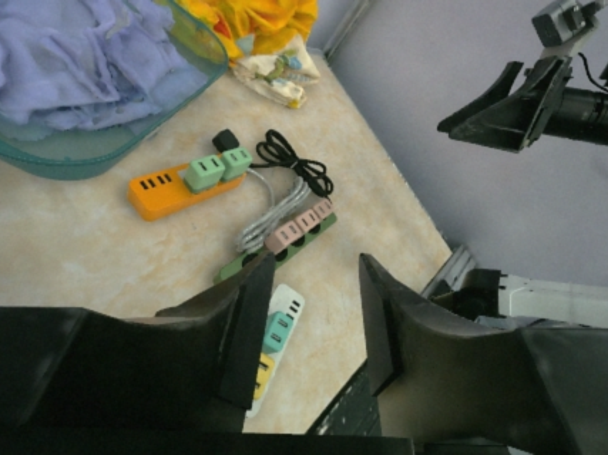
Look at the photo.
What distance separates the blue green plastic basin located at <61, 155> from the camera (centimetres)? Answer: The depth is 36 cm.
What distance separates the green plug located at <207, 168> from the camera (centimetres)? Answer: The depth is 37 cm.
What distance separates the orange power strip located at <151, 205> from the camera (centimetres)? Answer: The depth is 36 cm.
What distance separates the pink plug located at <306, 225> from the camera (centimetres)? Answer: The depth is 42 cm.
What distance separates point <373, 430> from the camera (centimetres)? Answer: The depth is 41 cm.
